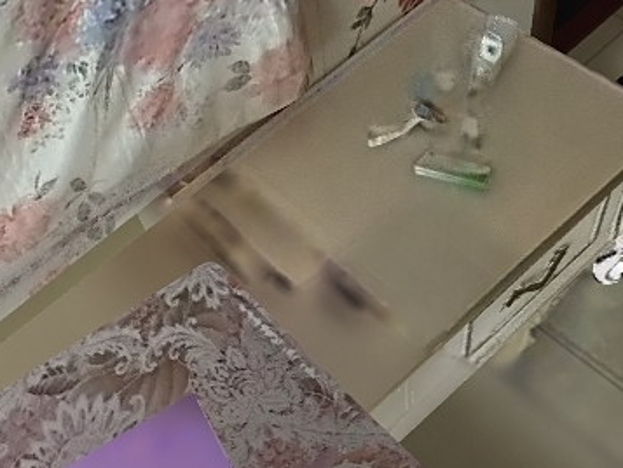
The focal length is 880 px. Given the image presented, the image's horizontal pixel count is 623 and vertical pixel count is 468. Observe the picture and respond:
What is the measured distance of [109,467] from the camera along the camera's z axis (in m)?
0.662

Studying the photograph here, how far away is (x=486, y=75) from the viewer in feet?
4.887

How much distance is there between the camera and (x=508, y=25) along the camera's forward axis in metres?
1.496

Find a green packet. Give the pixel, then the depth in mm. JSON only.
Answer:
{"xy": [470, 173], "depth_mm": 1374}

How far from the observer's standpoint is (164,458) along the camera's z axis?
660 millimetres

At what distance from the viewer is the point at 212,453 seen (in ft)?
2.153

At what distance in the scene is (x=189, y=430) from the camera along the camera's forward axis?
67.2cm
